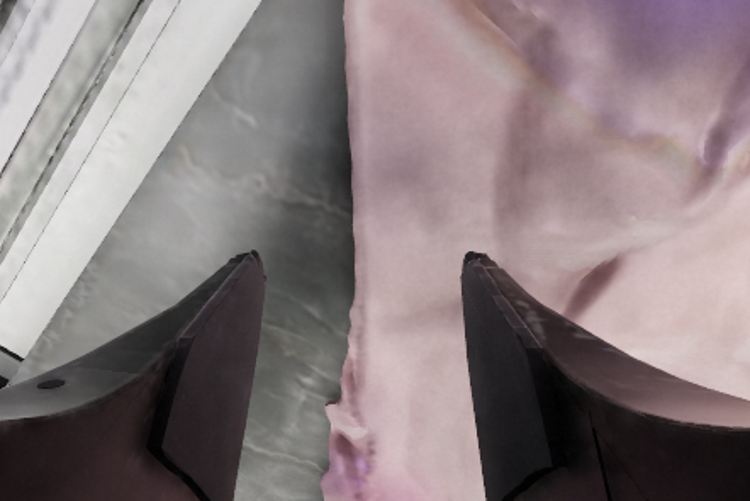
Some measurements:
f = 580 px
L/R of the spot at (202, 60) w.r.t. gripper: Left.
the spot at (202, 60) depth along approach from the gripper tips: 62 mm.
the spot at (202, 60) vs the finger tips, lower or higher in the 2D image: Higher.
